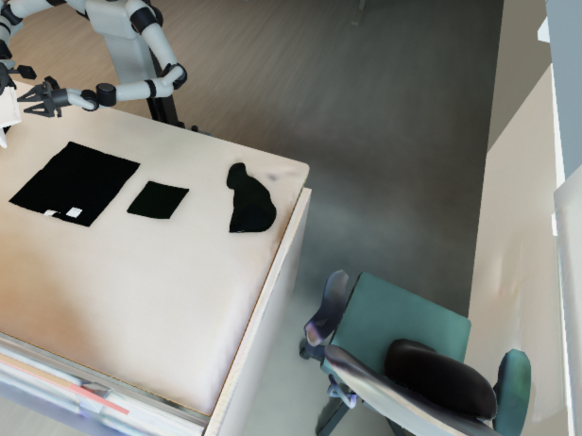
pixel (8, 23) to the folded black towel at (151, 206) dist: 0.96 meters.
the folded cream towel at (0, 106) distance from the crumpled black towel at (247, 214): 0.85 meters.
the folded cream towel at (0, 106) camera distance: 1.15 meters.
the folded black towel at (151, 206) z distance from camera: 1.24 meters.
